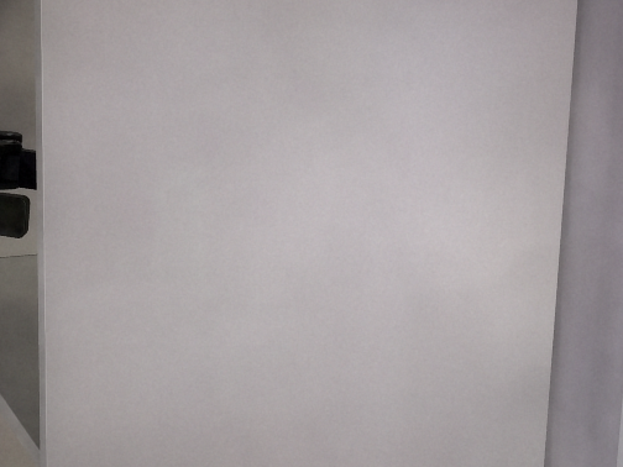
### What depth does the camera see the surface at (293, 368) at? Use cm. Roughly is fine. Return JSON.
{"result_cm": 88}

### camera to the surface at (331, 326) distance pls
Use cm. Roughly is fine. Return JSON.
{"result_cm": 88}

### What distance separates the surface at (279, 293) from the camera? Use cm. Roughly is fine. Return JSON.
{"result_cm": 87}

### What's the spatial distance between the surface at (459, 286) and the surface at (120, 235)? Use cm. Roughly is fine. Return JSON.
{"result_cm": 19}

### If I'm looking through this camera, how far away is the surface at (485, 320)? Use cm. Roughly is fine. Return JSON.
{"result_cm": 92}

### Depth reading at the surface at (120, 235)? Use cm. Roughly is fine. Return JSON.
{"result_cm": 82}

